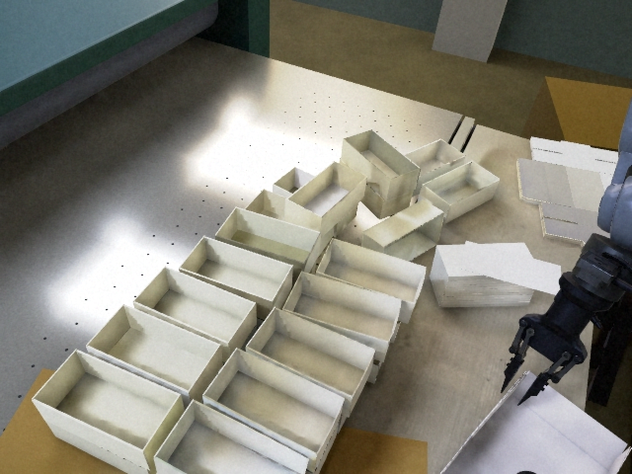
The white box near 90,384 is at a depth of twenty-seven inches.
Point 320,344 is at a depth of twenty-nine inches.
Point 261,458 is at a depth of twenty-five inches.
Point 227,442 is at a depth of twenty-five inches.
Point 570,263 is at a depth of thirty-eight inches.
